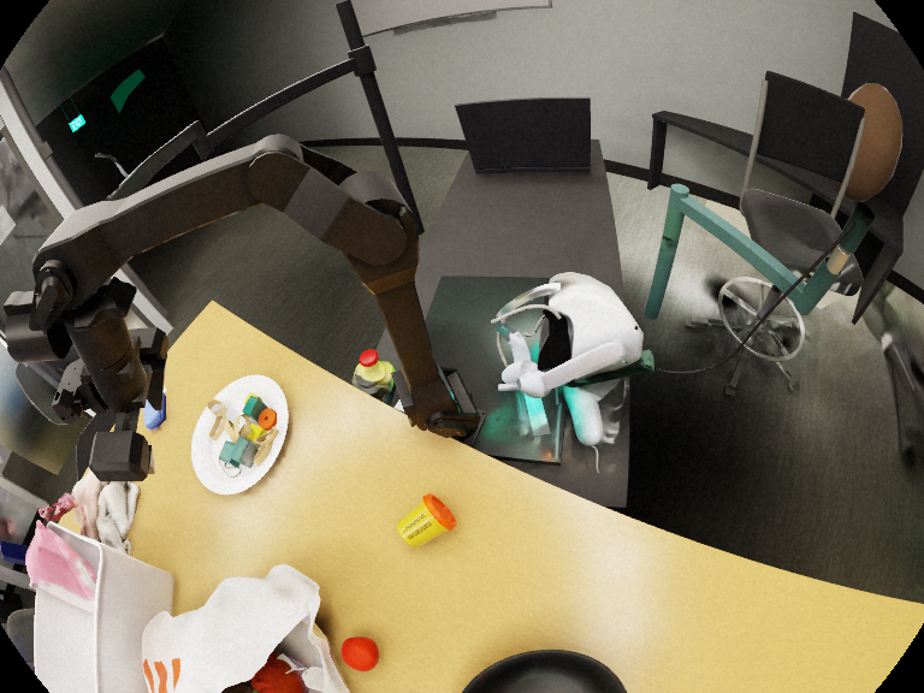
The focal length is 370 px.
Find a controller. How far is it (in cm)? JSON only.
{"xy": [585, 432], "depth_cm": 50.4}
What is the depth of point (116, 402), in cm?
24.0
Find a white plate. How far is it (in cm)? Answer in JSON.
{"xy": [273, 397], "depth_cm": 57.3}
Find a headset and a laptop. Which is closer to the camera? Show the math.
Headset: pixel (598, 321), depth ~ 42.9 cm
Laptop: pixel (515, 141), depth ~ 94.2 cm
Comparison: 42.9 < 94.2
Closer to the camera: headset
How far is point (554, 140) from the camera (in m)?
0.911
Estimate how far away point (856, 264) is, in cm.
70.6
